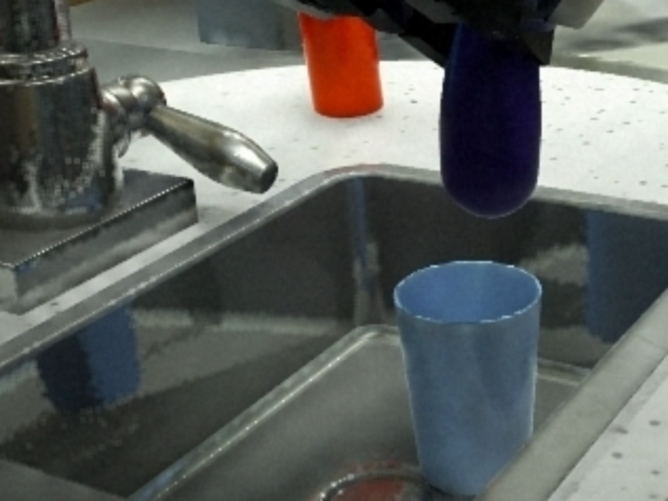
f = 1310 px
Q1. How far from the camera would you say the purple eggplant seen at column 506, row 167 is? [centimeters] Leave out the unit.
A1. 36.8

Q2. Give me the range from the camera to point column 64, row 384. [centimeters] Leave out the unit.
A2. 41.7

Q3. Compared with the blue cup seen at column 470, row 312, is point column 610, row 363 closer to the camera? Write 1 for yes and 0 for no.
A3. 1

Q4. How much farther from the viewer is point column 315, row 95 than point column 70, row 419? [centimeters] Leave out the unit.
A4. 19.0

